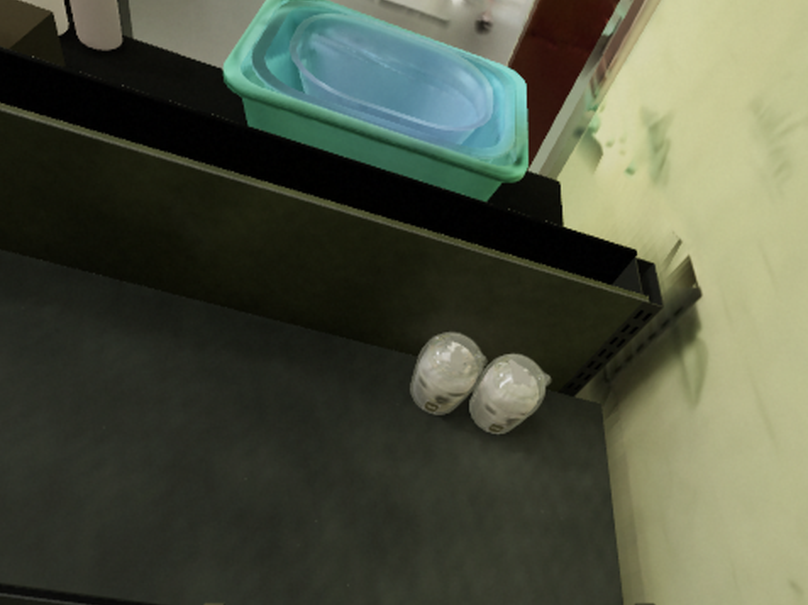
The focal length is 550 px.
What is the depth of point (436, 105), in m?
0.817
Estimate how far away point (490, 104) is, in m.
0.731
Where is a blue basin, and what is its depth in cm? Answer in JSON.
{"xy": [393, 90], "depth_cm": 81.2}
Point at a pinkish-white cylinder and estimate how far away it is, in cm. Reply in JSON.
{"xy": [104, 24], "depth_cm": 80.1}
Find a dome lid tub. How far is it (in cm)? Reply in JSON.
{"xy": [483, 405], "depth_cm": 62.0}
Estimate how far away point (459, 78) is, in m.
0.787
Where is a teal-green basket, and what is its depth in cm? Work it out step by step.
Pixel: (271, 58)
Opposite edges: (262, 34), (514, 118)
Size in pixels = sqrt((514 - 262)^2 + (118 - 34)^2) = 266 px
Actual size ≈ 33.2 cm
Distance from the camera = focal length * actual size / size in pixels = 550 * 33.2 / 266 = 68.6 cm
